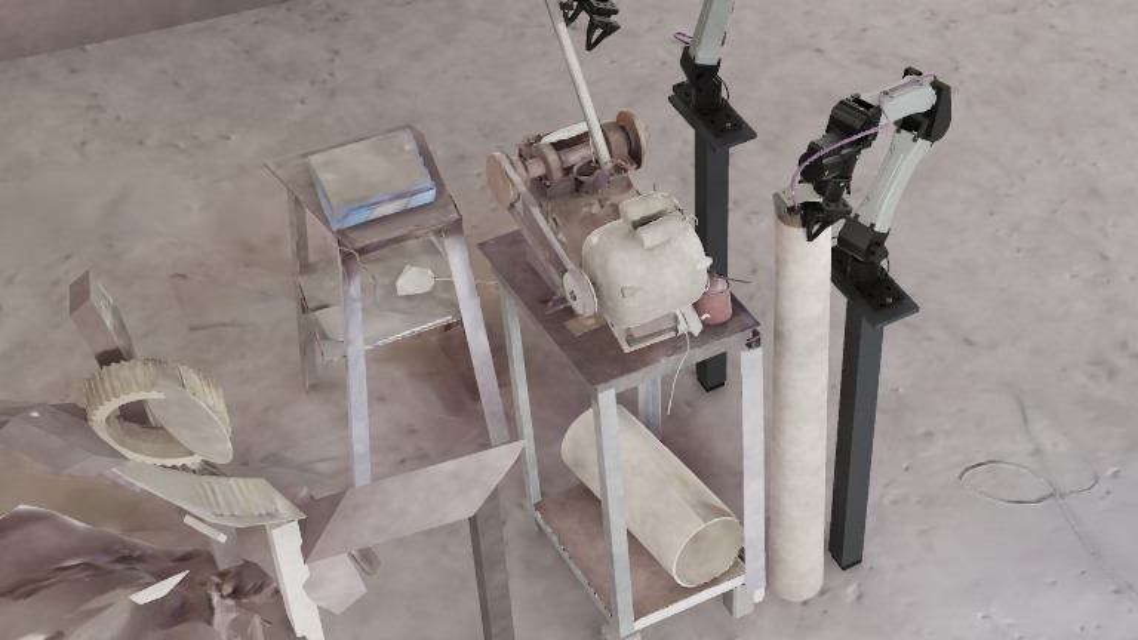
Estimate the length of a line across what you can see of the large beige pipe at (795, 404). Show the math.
True size ≈ 11.0 cm
Edge pixels: (772, 404), (826, 405)
Size in the image = sqrt((826 - 772)^2 + (405 - 404)^2) = 54 px
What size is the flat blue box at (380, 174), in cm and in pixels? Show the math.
True size ≈ 24.2 cm
Edge pixels: (318, 194), (423, 162)
Size in the image = sqrt((423 - 318)^2 + (194 - 162)^2) = 110 px
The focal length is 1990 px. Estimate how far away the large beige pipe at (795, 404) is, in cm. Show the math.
Distance = focal length * true size / size in the image = 1990 * 11.0 / 54 = 405.4 cm
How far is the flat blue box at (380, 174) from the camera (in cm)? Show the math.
Distance = focal length * true size / size in the image = 1990 * 24.2 / 110 = 437.8 cm
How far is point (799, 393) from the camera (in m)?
3.984
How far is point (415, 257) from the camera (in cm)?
466.9
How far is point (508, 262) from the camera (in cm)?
408.5
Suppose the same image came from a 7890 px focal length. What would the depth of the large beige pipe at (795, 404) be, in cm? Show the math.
Distance = focal length * true size / size in the image = 7890 * 11.0 / 54 = 1607.2 cm
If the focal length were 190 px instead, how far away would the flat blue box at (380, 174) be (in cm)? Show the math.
Distance = focal length * true size / size in the image = 190 * 24.2 / 110 = 41.8 cm
